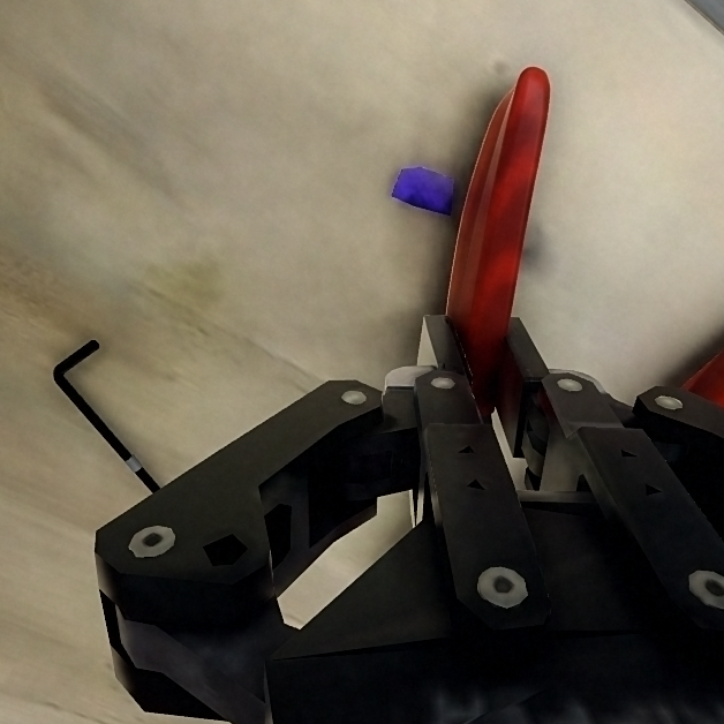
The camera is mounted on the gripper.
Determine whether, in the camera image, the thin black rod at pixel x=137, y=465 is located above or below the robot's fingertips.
below
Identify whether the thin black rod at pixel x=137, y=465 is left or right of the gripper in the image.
left
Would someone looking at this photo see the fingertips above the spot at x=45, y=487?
yes
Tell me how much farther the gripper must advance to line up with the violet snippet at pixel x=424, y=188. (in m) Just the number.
0.006
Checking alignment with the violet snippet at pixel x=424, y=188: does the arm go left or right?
left
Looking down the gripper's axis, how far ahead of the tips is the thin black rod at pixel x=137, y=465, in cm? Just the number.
0.7
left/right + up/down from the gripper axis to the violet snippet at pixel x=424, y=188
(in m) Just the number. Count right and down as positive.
[-0.013, -0.044]
